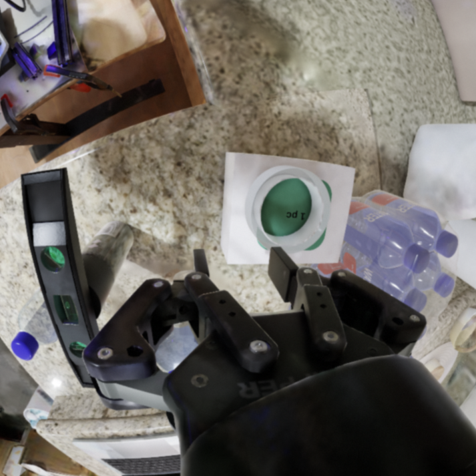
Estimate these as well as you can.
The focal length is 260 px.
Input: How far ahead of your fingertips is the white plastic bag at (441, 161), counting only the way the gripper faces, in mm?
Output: about 85 mm
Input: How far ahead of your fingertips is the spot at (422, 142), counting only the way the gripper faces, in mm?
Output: about 134 mm
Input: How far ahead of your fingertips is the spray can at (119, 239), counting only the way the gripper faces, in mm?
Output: about 141 mm
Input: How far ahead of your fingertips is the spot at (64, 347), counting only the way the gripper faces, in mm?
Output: about 10 mm
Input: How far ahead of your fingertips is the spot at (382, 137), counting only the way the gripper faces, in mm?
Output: about 198 mm
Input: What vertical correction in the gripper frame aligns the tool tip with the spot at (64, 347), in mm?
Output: down: 94 mm
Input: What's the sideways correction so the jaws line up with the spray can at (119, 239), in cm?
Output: left: 11.7 cm
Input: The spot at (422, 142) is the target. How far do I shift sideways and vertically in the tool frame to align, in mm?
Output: right: 328 mm and up: 122 mm
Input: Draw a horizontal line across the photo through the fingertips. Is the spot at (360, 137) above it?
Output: yes
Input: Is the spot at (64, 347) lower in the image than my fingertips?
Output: yes
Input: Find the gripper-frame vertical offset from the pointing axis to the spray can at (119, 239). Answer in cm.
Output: down: 3.4 cm
